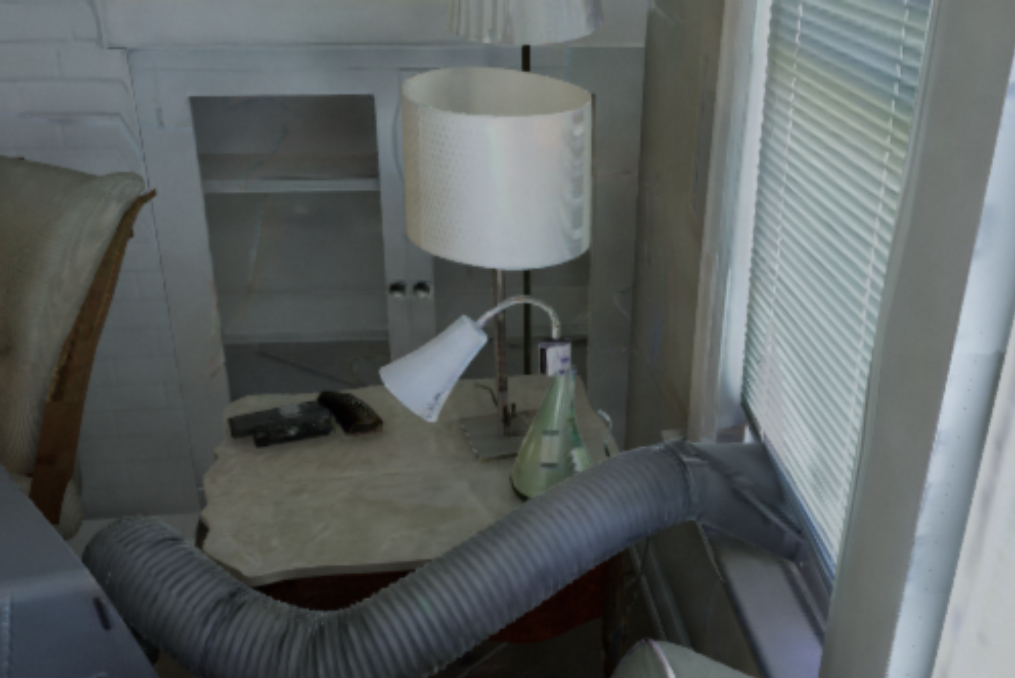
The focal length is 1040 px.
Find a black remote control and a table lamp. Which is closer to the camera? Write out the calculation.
Black remote control: at (295, 433), depth: about 182.5 cm
Table lamp: at (500, 185), depth: about 148.3 cm
Depths: 148.3 < 182.5
Closer to the camera: table lamp
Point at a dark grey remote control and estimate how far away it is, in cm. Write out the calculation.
Position in the image: (265, 420)
Edges: (229, 428), (327, 409)
Apparent size = sqrt((327 - 229)^2 + (428 - 409)^2) = 100 px
Real size: about 17.2 cm
Depth = focal length * real size / apparent size = 1040 * 17.2 / 100 = 178.9 cm
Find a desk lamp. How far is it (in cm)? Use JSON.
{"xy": [447, 353], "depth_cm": 151.5}
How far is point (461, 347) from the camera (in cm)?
151.6
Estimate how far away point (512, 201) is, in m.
1.50
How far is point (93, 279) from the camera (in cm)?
168.6
